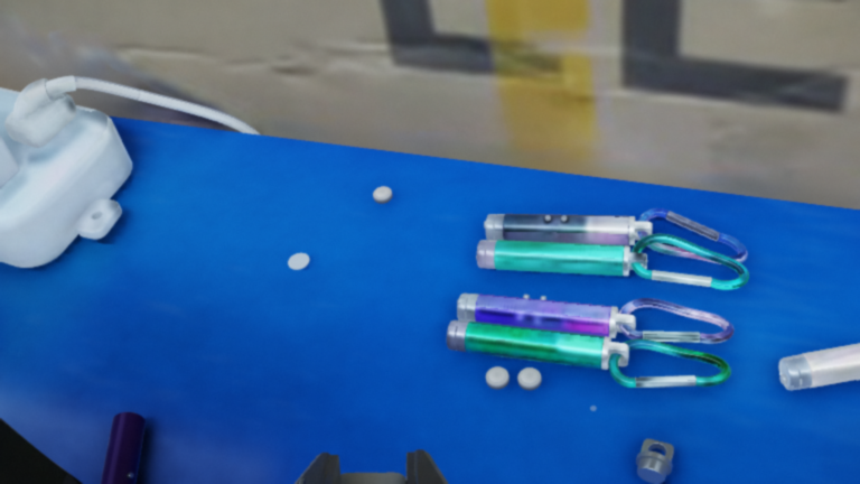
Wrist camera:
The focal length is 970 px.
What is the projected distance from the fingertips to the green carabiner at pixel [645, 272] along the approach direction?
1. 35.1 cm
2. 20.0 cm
2. 20.0 cm

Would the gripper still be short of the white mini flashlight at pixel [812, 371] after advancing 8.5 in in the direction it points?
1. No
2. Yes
1. No

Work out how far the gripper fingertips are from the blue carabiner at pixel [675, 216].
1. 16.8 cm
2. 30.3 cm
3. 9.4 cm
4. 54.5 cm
2. 30.3 cm

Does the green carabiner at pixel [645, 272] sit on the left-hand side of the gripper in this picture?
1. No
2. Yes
1. No

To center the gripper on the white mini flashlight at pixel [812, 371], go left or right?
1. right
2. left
1. right

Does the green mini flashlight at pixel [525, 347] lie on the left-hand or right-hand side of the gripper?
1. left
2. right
2. right

